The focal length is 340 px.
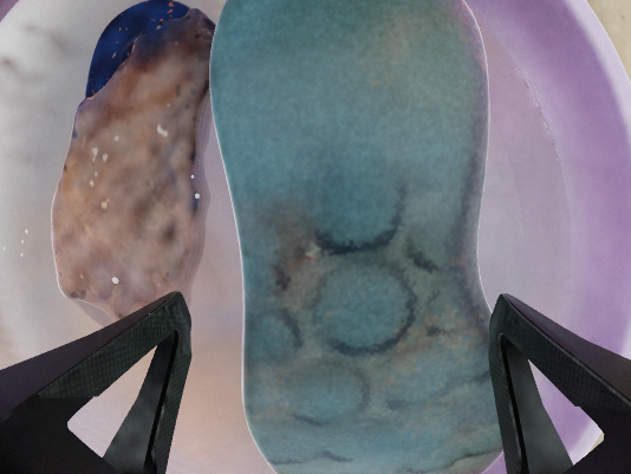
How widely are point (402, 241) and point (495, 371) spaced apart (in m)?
0.051

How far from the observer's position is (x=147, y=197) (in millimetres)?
135

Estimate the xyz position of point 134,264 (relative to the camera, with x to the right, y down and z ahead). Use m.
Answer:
(-0.082, 0.014, 0.141)

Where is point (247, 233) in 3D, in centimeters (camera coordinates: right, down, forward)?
(-2.1, -0.1, 10.6)

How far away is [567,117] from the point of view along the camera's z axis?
117 mm

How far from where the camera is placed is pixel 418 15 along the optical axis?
9.3 centimetres

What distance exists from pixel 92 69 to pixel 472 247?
17.9 centimetres

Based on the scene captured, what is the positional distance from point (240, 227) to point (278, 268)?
0.018 m

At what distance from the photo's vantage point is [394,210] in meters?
0.104

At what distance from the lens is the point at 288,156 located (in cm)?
10.1

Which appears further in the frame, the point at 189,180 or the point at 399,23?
the point at 189,180

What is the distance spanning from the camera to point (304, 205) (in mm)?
104

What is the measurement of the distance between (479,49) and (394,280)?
0.278ft

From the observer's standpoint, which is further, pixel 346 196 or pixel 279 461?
pixel 279 461

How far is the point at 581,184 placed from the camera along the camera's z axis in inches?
4.90

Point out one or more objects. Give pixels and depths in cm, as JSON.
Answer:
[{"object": "shoe", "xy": [370, 220], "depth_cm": 10.4}]

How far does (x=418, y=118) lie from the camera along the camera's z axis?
0.099 metres

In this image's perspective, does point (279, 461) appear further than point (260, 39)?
Yes
